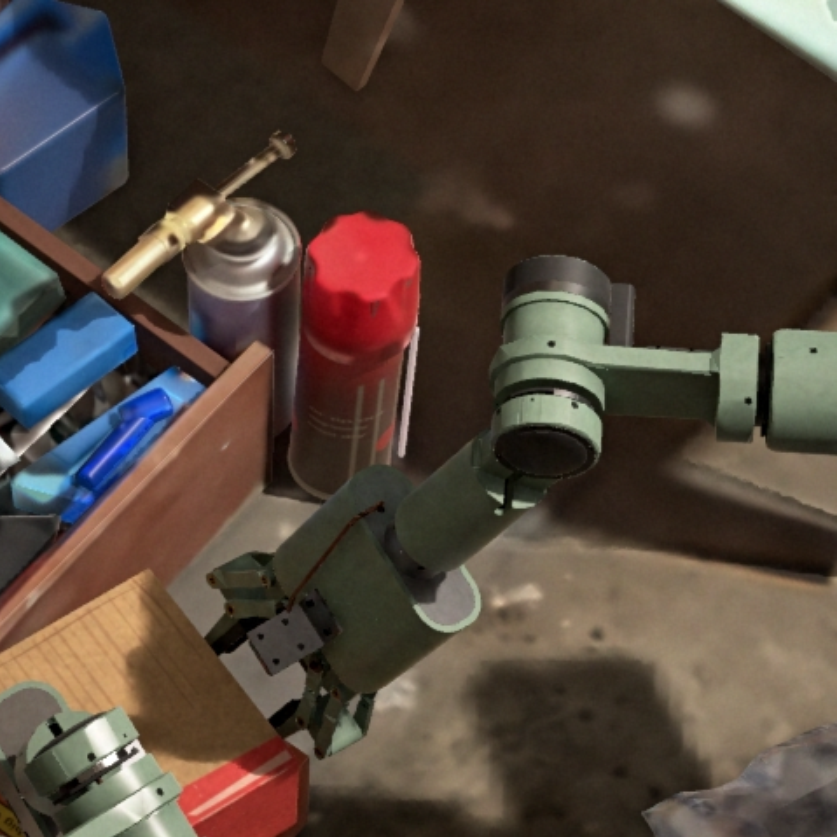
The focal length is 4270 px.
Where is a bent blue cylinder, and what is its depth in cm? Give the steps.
Location: (91, 477)
Endpoints: (76, 480), (165, 390)
Apparent span = √((165 - 76)² + (480 - 390)²) = 127 px
Actual span ≈ 7.7 cm
Distance from the camera = focal length · actual span / apparent span = 4270 · 7.7 / 127 = 258.9 cm
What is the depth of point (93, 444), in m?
2.525
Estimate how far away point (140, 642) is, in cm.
240.3
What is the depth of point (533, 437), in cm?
214.0
